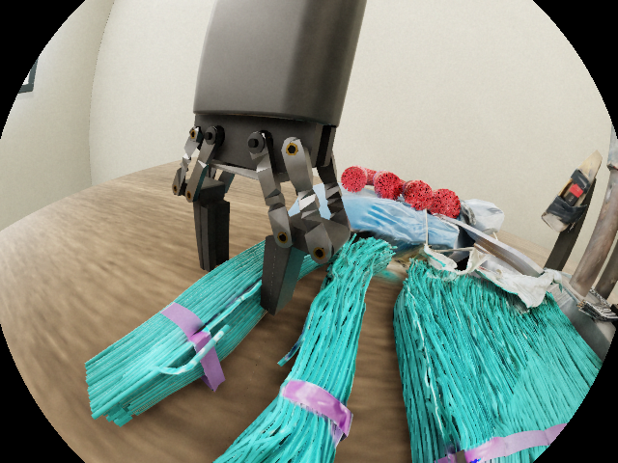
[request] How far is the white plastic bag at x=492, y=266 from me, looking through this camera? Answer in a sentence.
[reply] The camera depth at the white plastic bag at x=492, y=266 is 0.204 m.
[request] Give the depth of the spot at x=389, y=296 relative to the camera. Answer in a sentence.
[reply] Seen from the camera, the spot at x=389, y=296 lies at a depth of 0.213 m.
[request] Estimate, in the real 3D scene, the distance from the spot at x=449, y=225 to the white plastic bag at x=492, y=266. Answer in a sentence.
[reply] The spot at x=449, y=225 and the white plastic bag at x=492, y=266 sit about 0.083 m from each other.
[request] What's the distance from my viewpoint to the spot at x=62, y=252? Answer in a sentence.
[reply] The spot at x=62, y=252 lies at roughly 0.144 m from the camera.
